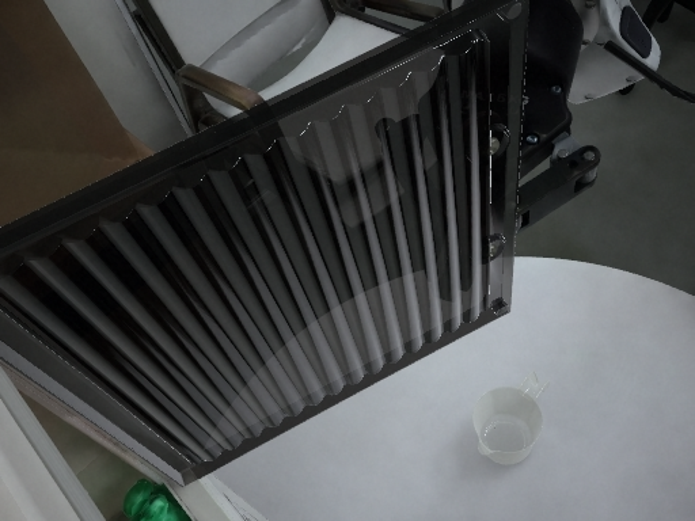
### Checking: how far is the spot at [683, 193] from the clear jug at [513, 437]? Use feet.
4ft

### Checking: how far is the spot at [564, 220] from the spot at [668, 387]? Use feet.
4ft

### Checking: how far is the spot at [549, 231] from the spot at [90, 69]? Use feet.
4ft

